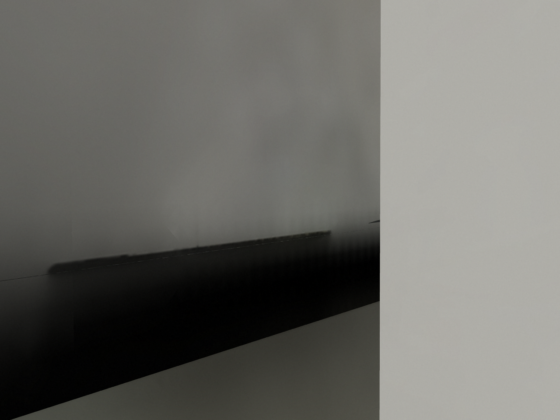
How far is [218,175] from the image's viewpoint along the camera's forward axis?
1.207 meters

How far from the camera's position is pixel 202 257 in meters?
1.178

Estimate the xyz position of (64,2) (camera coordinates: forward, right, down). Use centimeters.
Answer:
(94.1, -27.7, -26.8)

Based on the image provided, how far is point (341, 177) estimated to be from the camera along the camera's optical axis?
1.543m

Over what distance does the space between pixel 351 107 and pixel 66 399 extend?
2.907 ft

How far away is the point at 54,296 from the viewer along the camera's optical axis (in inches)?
36.96

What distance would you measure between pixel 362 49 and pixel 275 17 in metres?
0.333

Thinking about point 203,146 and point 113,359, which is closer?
point 113,359

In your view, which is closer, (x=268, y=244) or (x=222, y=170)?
(x=222, y=170)

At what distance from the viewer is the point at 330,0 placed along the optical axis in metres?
1.487

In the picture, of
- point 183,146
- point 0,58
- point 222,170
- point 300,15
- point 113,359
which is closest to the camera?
point 0,58

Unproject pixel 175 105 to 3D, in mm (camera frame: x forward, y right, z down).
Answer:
(1117, -160, -160)

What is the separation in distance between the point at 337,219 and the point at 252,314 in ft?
1.102

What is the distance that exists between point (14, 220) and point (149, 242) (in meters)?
0.235

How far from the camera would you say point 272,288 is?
134.2 centimetres

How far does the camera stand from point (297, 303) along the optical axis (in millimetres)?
1413

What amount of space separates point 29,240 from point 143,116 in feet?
0.851

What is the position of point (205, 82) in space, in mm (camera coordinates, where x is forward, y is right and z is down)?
(1173, -120, -204)

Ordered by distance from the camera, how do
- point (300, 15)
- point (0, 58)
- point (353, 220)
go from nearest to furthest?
1. point (0, 58)
2. point (300, 15)
3. point (353, 220)

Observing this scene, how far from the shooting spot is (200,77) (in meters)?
1.163

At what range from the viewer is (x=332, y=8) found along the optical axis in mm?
1493

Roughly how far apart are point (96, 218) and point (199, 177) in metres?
0.220
